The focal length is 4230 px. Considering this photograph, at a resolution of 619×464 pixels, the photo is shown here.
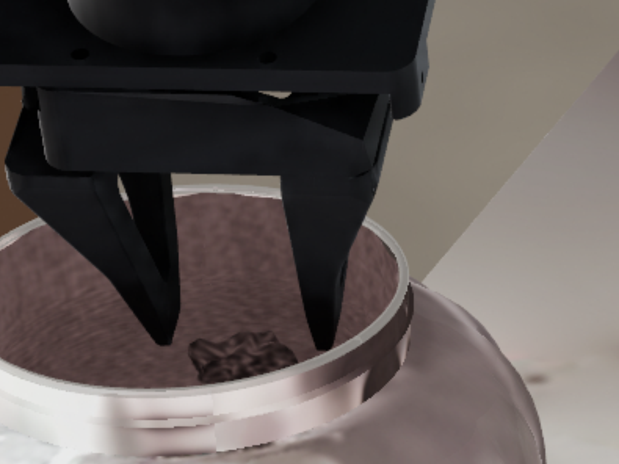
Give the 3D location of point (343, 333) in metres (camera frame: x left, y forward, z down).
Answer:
(-0.008, 0.986, 0.024)

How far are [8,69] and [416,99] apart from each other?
0.086m

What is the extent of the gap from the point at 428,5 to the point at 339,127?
32 millimetres

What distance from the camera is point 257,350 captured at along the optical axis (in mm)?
970

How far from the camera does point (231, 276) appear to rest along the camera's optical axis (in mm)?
999

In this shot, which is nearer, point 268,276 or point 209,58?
point 209,58

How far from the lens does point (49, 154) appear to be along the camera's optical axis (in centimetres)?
90.0

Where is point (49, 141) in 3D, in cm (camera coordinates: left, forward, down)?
(5.5, 89.7, -1.9)

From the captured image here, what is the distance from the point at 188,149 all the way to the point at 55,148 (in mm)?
29

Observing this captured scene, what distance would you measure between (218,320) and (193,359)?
0.101ft

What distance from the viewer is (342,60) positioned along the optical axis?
2.872 feet

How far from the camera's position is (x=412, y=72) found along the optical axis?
0.874 metres

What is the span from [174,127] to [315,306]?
6.8 centimetres

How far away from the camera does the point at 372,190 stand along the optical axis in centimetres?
89.3

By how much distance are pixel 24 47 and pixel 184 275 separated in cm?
12.4

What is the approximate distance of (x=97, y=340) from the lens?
997 mm

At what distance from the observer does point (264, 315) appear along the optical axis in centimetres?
99.9

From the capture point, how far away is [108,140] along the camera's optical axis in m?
0.894

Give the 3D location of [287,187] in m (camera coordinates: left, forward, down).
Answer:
(0.005, 0.893, -0.009)

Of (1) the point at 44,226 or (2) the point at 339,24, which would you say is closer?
(2) the point at 339,24

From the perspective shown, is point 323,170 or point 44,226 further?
point 44,226
